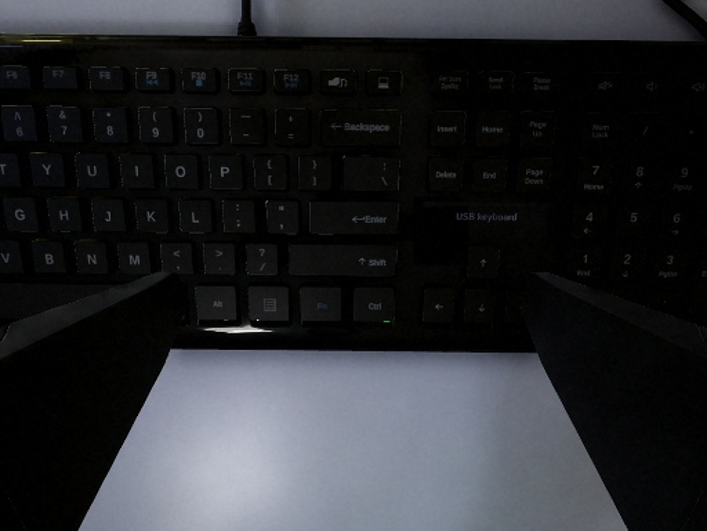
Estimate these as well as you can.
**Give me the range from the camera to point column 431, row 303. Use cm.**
18.6

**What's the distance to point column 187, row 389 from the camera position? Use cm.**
20.7

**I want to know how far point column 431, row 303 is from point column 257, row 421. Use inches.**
4.2

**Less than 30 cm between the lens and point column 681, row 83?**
Yes.

